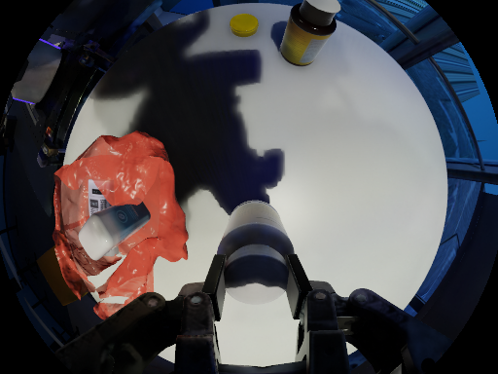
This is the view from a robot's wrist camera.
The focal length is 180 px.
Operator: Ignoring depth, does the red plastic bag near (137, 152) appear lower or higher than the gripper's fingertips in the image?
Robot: Higher
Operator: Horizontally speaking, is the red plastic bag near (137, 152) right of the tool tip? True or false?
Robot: False
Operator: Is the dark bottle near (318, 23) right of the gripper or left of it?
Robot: Right
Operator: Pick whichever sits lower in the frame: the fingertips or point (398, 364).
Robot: Point (398, 364)
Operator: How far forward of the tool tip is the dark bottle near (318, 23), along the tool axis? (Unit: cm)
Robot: 3.2 centimeters
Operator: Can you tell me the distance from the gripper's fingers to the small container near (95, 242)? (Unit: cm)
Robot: 16.1 centimeters
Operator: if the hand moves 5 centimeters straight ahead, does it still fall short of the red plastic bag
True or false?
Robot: True
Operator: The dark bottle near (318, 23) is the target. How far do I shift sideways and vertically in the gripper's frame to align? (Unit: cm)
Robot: Right 6.1 centimeters / up 20.3 centimeters
